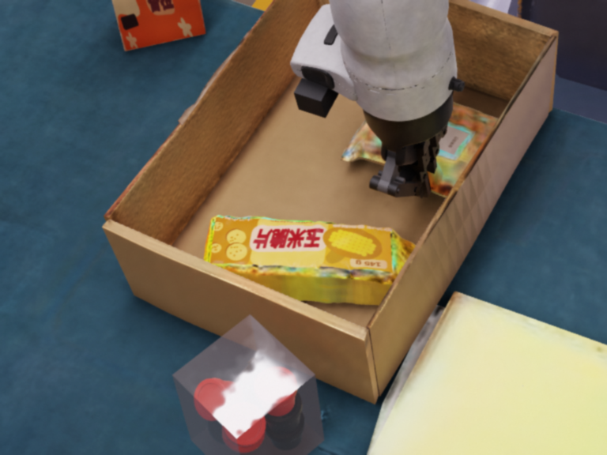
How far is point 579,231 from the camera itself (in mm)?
1333

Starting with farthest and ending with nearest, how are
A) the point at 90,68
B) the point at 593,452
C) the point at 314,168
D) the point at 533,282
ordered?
the point at 90,68 → the point at 314,168 → the point at 533,282 → the point at 593,452

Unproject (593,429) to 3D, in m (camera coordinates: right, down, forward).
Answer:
(0.235, 0.164, 1.204)

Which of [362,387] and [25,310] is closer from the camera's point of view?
[362,387]

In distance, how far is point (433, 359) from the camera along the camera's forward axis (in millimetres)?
1255

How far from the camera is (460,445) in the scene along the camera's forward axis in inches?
47.43

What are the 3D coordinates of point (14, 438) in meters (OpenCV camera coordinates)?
(-0.244, 0.178, 1.252)

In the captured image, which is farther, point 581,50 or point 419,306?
point 581,50

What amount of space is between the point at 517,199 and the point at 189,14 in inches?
15.18

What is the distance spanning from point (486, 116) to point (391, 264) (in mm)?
207

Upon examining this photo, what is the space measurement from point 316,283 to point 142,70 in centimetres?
34.6

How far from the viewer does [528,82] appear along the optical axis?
1.297 metres

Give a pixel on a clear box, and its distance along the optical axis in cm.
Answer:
(258, 399), 113.3 cm

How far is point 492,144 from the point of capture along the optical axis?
1270mm

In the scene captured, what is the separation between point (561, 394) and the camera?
4.021 ft

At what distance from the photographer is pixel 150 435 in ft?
4.077

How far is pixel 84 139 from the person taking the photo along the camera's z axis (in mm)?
1445

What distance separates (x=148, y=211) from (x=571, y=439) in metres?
0.410
